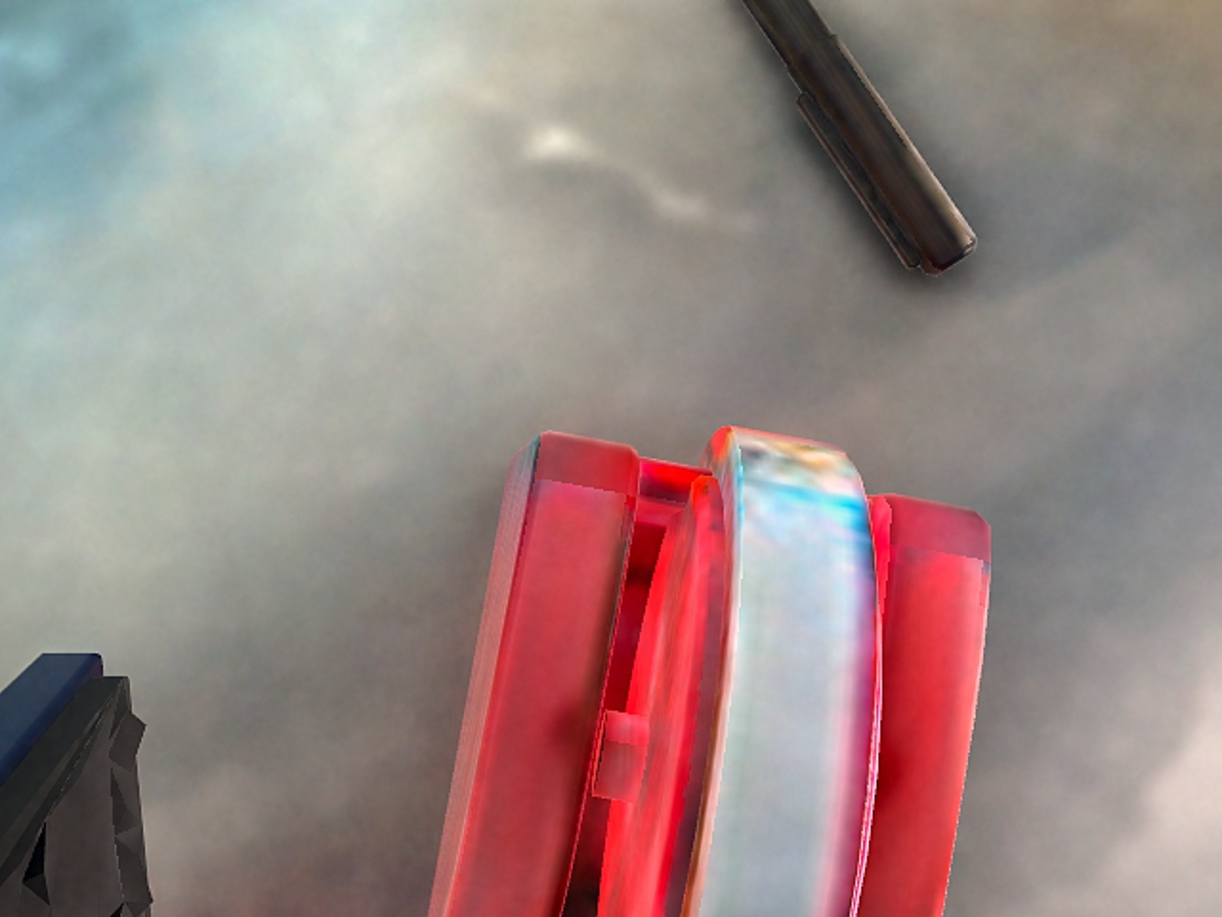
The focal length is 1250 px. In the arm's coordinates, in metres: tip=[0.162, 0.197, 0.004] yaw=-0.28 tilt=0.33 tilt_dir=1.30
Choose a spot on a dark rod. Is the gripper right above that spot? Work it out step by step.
Dark rod: pixel (886, 149)
Spot straight below the gripper: (719, 774)
Gap right in the picture ≈ 0.041 m
Gap up in the picture ≈ 0.085 m
Picture right, in the arm's axes = (cos(yaw), sin(yaw)) = (cos(-0.28), sin(-0.28)) = (0.961, -0.276)
Picture up, in the arm's axes = (-sin(yaw), cos(yaw)) = (0.276, 0.961)
Move = gap right * picture right + gap up * picture up = 0.041 * (0.961, -0.276) + 0.085 * (0.276, 0.961) = (0.063, 0.070) m
Goal = tip + move = (0.162, 0.197) + (0.063, 0.070) = (0.225, 0.267) m
Length of the move = sqrt(0.063^2 + 0.070^2) = 0.094 m
Lined up (within 0.02 m)? 0.094 >= 0.02, so no
